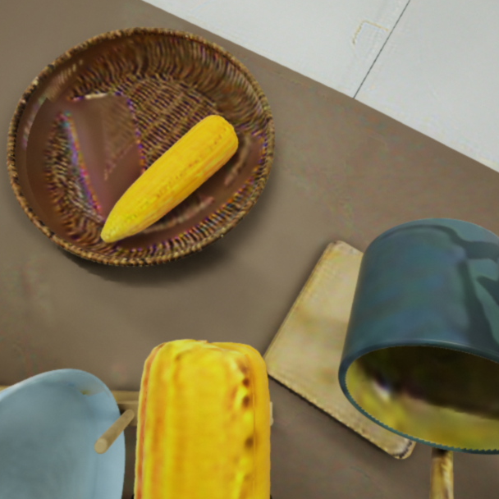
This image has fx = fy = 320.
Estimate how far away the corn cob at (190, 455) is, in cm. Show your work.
Actual size ≈ 4.6 cm
Edge pixels: (136, 455), (269, 455)
Size in pixels = 269 - 136 = 133 px
Depth = focal length * actual size / size in pixels = 320 * 4.6 / 133 = 11.1 cm
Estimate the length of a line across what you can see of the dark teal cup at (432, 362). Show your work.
Actual size ≈ 11.7 cm
Edge pixels: (432, 218), (432, 446)
Size in pixels = 446 - 218 = 228 px
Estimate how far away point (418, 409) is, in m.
0.173
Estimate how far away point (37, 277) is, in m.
0.347
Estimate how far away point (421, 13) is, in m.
0.440
